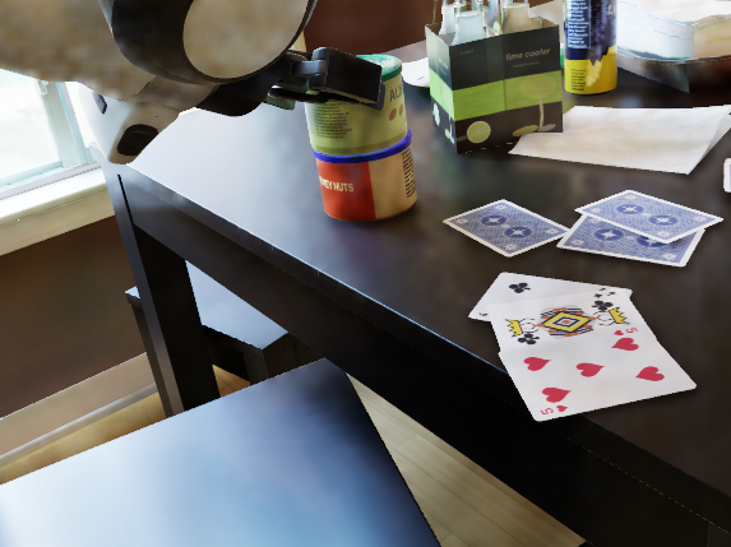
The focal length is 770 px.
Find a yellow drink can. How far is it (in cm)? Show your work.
Location: (591, 8)
Opposite edges: (564, 27), (617, 27)
Apparent size = 617 - 564 = 53 px
Physical size ~ 5.7 cm
Depth = focal length * physical size / apparent size = 770 * 5.7 / 53 = 82.8 cm
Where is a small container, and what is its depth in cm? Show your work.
Location: (362, 188)
Opposite edges: (321, 193), (414, 180)
Apparent size = sqrt((414 - 321)**2 + (193 - 180)**2) = 94 px
Physical size ~ 8.2 cm
Depth = focal length * physical size / apparent size = 770 * 8.2 / 94 = 67.2 cm
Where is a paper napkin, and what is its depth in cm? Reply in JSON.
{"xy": [681, 128], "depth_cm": 73.6}
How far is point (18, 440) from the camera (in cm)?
166.7
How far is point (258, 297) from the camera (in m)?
0.756
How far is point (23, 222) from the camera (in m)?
1.542
